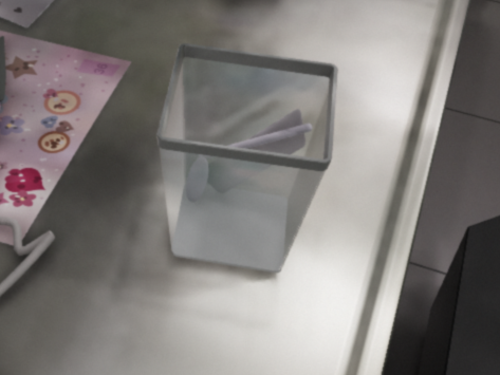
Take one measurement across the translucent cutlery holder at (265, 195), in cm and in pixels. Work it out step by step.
Real size ≈ 13.2 cm
Edges: (227, 265), (257, 53)
Size in pixels = √((257 - 227)² + (265 - 53)²) = 214 px
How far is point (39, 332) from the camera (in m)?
0.524
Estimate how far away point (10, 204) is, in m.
0.591
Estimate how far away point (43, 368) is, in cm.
50.7
